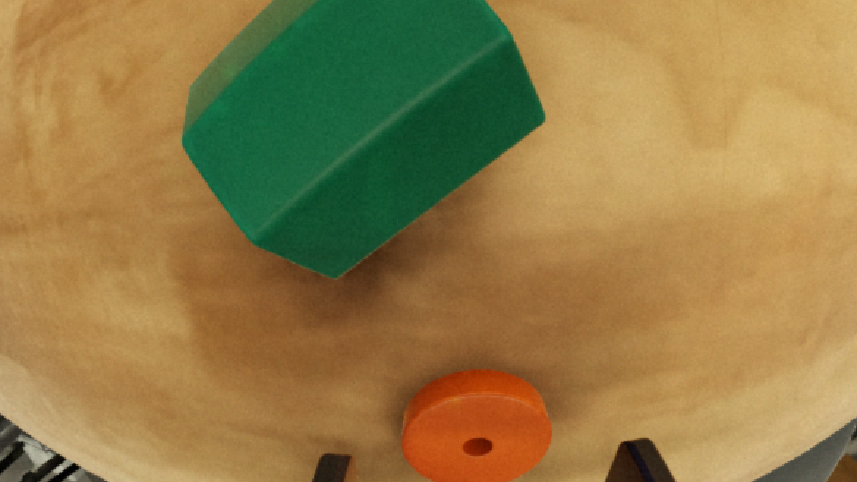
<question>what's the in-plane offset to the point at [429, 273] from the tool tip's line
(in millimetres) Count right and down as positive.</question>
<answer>(-13, -44)</answer>
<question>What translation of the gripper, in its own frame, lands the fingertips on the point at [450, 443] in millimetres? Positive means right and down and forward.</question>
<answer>(-9, -3, +5)</answer>
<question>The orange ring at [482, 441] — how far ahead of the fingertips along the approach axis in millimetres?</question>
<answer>10</answer>
